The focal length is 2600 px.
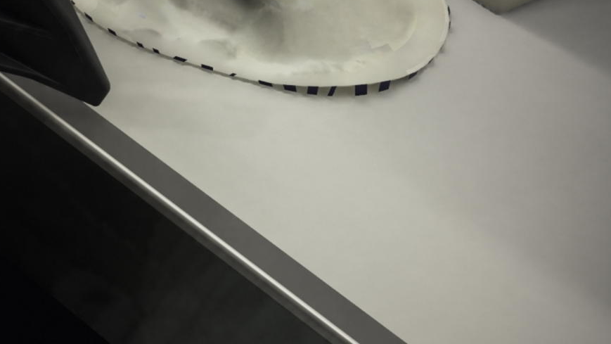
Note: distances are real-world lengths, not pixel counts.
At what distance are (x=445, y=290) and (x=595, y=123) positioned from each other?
5.39 inches

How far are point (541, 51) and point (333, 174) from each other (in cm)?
13.5

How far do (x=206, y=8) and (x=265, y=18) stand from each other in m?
0.025

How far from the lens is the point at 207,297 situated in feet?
3.119

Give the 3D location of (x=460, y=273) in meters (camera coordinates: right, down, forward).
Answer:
(0.056, 0.037, 0.941)

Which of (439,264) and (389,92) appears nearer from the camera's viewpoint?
(439,264)

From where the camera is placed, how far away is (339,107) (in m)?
1.022

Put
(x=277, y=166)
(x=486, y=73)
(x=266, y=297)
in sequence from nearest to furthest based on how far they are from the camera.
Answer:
(x=266, y=297) → (x=277, y=166) → (x=486, y=73)

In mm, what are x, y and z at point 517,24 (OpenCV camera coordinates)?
(89, -62, 1090)

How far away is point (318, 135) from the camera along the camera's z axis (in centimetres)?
100.4

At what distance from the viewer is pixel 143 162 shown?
38.24 inches

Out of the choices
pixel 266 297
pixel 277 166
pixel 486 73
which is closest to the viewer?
pixel 266 297

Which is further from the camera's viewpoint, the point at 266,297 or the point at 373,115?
the point at 373,115

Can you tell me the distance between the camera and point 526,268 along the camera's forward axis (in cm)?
94.9

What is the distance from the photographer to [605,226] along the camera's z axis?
97.6 cm

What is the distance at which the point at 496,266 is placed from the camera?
3.109 feet

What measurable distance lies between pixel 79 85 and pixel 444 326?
173 millimetres

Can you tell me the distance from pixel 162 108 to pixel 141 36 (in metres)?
0.047

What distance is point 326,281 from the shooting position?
92.8 cm

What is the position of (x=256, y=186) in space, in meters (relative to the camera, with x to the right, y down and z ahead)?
(-0.018, 0.006, 0.971)

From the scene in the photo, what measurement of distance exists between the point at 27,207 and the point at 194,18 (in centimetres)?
10.2

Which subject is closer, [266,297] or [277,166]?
[266,297]

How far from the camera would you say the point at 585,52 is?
1.078 m
